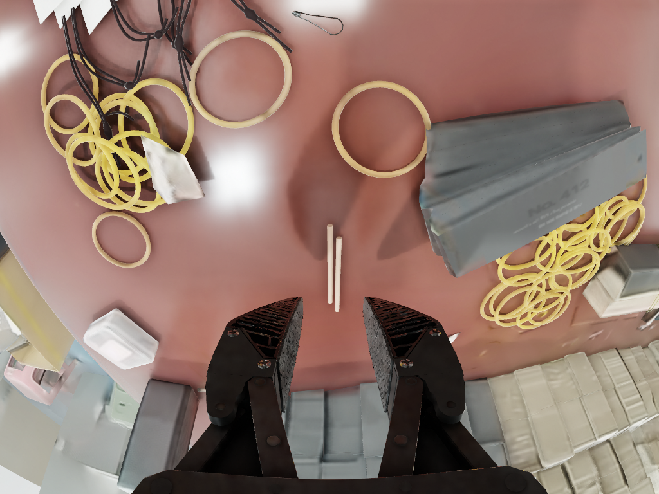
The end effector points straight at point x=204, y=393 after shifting 5 in left and 6 in down.
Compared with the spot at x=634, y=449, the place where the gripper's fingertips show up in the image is higher.
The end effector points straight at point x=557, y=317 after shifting 8 in right and 2 in down.
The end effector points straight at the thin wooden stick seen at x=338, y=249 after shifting 0 in right and 1 in up.
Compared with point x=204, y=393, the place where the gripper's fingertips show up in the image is higher.
